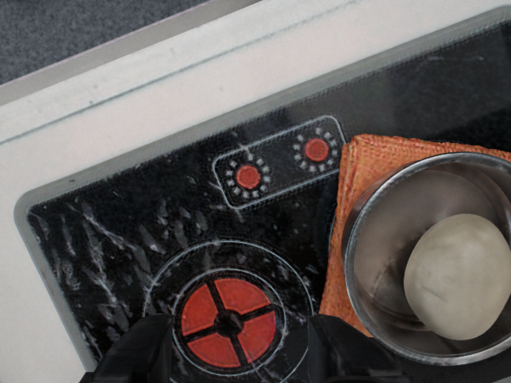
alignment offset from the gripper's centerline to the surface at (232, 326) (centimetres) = left 0.2, then down 2.0
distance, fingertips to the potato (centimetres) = 10.4
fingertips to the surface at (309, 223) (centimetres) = 8.2
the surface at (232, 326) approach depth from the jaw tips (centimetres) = 6.8
